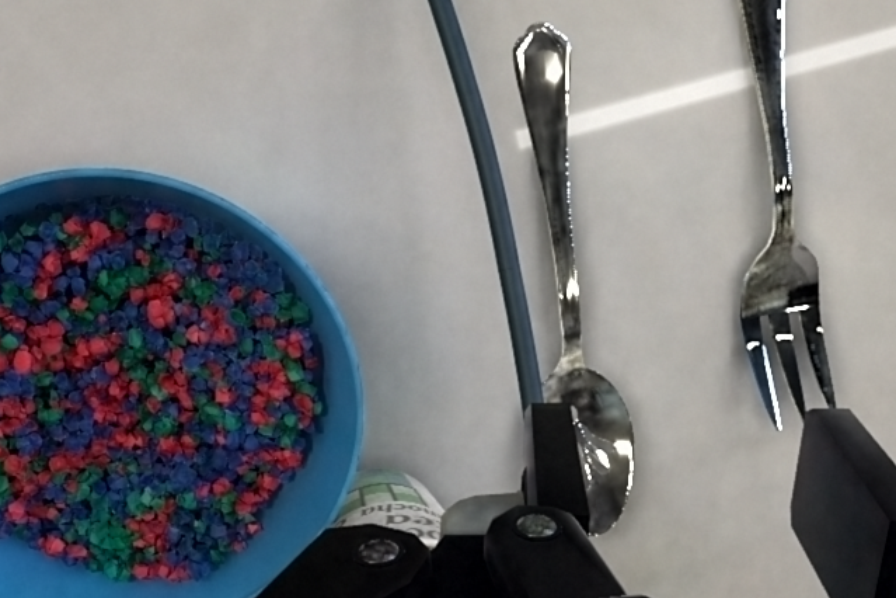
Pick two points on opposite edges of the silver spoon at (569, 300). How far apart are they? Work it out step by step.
Actual size ≈ 21.6 cm
Opposite edges: (525, 32), (607, 530)
Apparent size = √((607 − 525)² + (530 − 32)²) = 505 px
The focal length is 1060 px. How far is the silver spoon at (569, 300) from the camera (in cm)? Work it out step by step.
Distance from the camera = focal length × actual size / apparent size = 1060 × 21.6 / 505 = 45.3 cm
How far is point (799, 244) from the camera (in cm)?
47.3
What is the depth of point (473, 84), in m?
0.38
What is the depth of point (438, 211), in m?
0.45
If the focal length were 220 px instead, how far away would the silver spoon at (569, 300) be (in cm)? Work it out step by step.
Distance from the camera = focal length × actual size / apparent size = 220 × 21.6 / 505 = 9.4 cm
